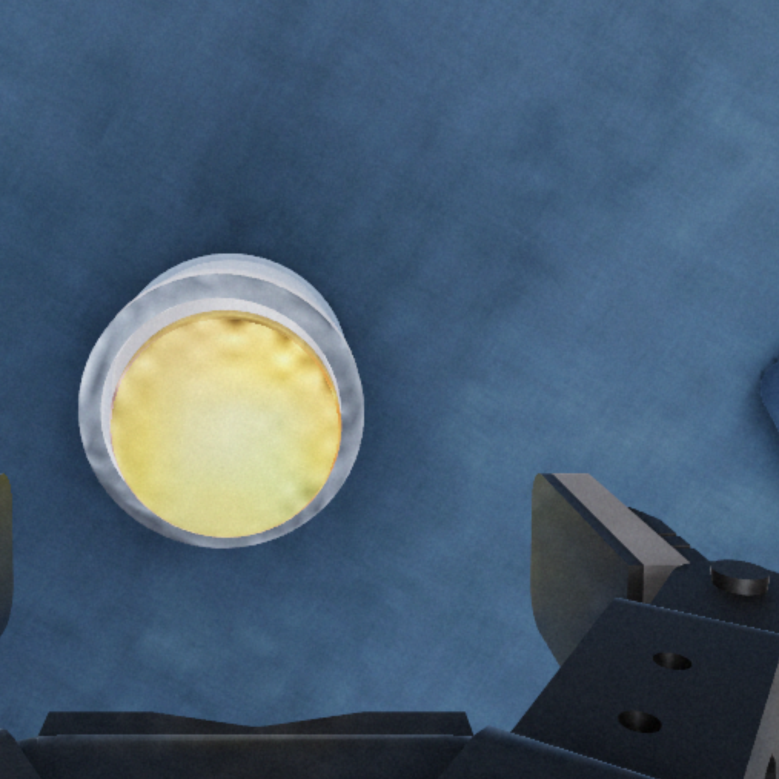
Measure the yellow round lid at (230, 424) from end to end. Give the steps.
True span ≈ 4.7 cm
Edge pixels: (109, 424), (340, 424)
Span in the image = 340 - 109 = 231 px
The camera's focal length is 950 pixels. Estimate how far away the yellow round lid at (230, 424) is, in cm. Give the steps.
Depth = focal length · true span / span in the image = 950 · 4.7 / 231 = 19.3 cm
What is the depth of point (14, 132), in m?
0.230
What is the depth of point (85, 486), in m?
0.245
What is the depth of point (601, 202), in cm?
23.3
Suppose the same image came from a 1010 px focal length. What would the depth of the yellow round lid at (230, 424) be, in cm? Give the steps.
Depth = focal length · true span / span in the image = 1010 · 4.7 / 231 = 20.5 cm
